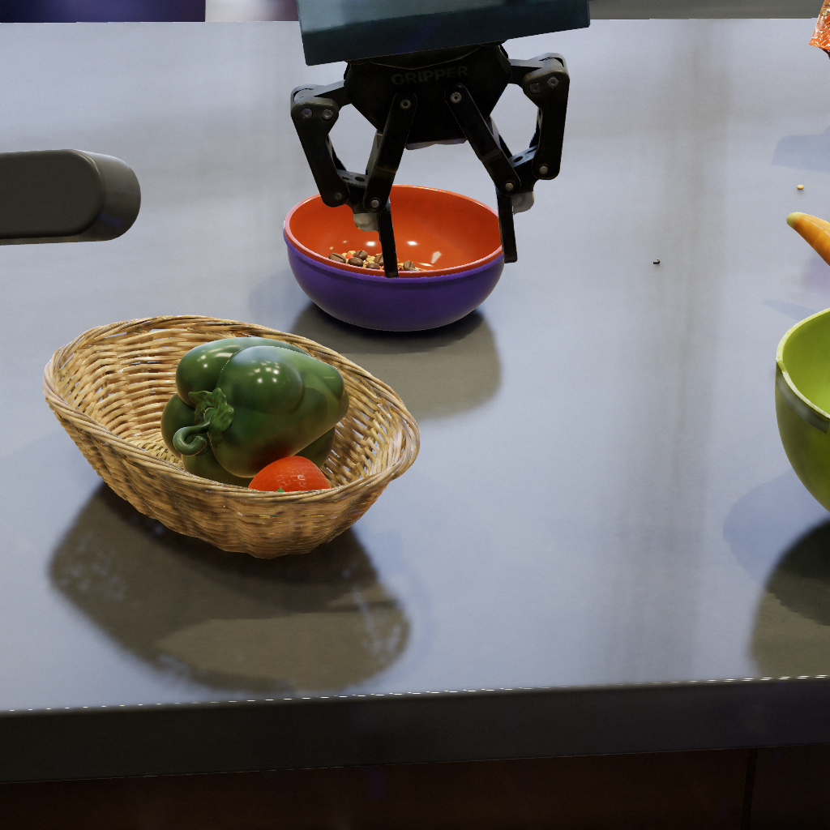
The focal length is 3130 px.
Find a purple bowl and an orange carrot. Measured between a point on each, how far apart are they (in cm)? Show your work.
Purple bowl: pixel (396, 299), depth ≈ 182.4 cm
Orange carrot: pixel (811, 228), depth ≈ 189.0 cm
Offset across the image ≈ 25.4 cm
Depth offset = 189.0 − 182.4 = 6.6 cm
Total distance = √(offset across the image² + depth offset²) = √(25.4² + 6.6²) = 26.2 cm
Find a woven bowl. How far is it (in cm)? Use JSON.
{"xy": [138, 454], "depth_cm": 156.9}
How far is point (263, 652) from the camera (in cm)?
152.0
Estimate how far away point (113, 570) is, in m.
1.586
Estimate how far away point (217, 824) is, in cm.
154.3
